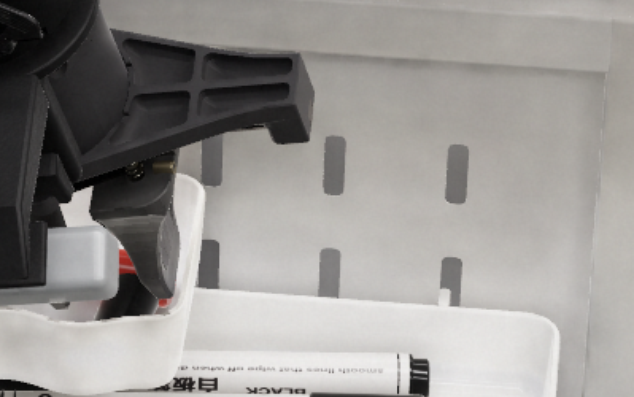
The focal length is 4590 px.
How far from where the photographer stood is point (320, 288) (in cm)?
186.2

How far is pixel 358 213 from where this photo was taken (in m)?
1.490

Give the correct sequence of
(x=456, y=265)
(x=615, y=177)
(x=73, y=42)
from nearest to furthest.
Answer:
1. (x=73, y=42)
2. (x=615, y=177)
3. (x=456, y=265)

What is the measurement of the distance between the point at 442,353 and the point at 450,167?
1.091ft

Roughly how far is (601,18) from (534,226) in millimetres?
83

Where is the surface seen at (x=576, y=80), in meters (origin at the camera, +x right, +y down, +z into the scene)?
(0.082, -0.038, 1.461)

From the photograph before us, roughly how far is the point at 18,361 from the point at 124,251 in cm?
5.8

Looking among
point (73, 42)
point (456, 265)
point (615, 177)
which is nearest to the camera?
point (73, 42)

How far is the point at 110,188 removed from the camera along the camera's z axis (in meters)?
1.377

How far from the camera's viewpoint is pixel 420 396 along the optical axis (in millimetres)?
1476

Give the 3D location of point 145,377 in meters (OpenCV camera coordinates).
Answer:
(-0.054, 0.056, 1.432)

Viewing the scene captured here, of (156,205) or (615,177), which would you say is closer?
(156,205)

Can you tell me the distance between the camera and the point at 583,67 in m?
1.447

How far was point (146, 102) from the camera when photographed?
53.96 inches

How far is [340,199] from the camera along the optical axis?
148.8 cm

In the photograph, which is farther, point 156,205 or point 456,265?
point 456,265

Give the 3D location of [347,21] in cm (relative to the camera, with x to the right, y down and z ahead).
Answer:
(1.0, -5.6, 144.7)

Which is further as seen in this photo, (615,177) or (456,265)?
(456,265)

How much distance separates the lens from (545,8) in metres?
1.443

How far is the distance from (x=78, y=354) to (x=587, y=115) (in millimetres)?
183

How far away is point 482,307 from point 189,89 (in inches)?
7.01

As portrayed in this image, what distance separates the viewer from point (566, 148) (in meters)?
1.473

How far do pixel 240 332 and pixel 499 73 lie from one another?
127 millimetres
